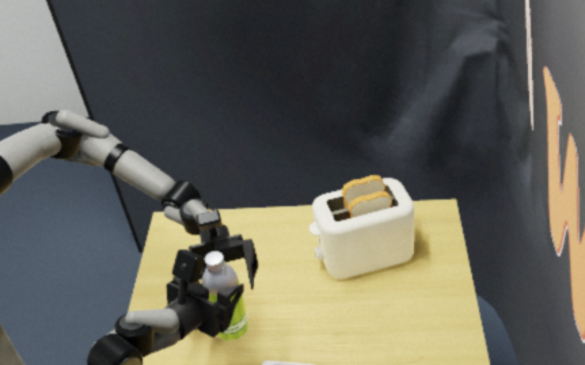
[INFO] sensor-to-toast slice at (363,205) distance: 150 centimetres
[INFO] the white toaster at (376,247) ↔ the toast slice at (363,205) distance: 10 centimetres
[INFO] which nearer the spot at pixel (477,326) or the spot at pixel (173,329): The spot at pixel (173,329)
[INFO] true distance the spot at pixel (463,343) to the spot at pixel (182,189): 64 centimetres
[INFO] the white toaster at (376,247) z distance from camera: 154 centimetres
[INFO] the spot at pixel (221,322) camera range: 113 centimetres
